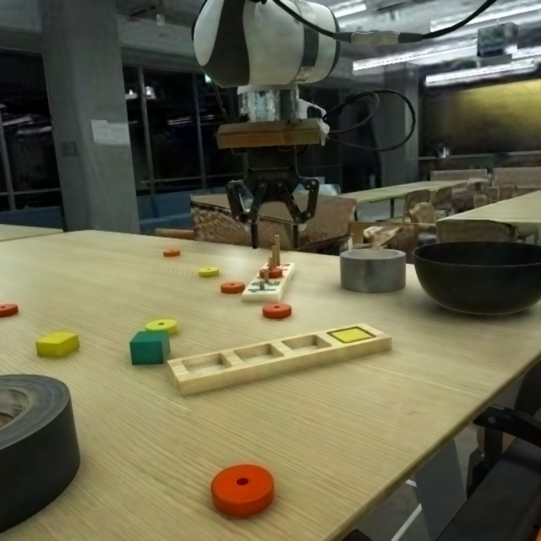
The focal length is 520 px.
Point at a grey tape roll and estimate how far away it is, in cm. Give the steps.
Pixel: (357, 265)
Edges: (339, 270), (405, 270)
Size in pixels = 405 - 339 = 66 px
Actual size ~ 9.3 cm
Depth = focal length * actual size / size in pixels = 520 * 9.3 / 66 = 73.3 cm
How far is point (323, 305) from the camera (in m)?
0.69
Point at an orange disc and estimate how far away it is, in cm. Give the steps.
Pixel: (252, 496)
Edges: (211, 490), (274, 490)
Size in pixels = 274 - 211 = 63 px
Actual size ~ 3.6 cm
Depth = focal length * actual size / size in pixels = 520 * 3.6 / 63 = 29.7 cm
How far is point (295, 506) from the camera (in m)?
0.29
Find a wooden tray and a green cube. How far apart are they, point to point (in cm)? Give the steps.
Wooden tray: at (228, 368), depth ~ 45.8 cm
Green cube: at (152, 347), depth ~ 51.1 cm
Difference in the image plane ~ 8.0 cm
Depth difference = 51.1 - 45.8 = 5.3 cm
Distance = sqrt(difference in the image plane**2 + depth difference**2) = sqrt(8.0**2 + 5.3**2) = 9.6 cm
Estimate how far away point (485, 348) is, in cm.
50.9
